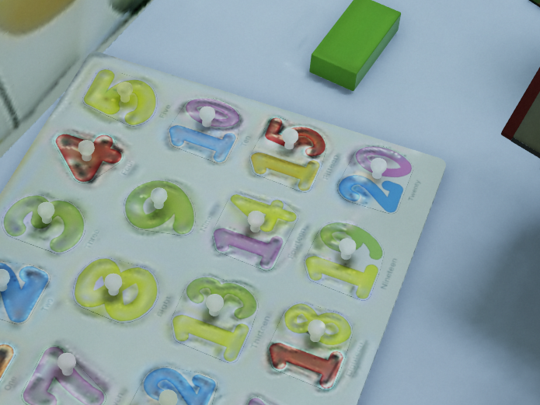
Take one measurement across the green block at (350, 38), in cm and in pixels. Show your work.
Physical size ≈ 3.2 cm
Endpoints: (333, 26), (377, 58)
Size in the image = √((377 − 333)² + (58 − 26)²) = 54 px
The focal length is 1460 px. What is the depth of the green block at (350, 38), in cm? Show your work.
Depth = focal length × physical size ÷ size in the image = 1460 × 3.2 ÷ 54 = 86.5 cm
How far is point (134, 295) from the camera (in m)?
0.735
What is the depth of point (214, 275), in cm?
74.6
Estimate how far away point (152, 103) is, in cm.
82.0
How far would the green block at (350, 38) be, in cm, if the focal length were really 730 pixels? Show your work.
Depth = focal length × physical size ÷ size in the image = 730 × 3.2 ÷ 54 = 43.3 cm
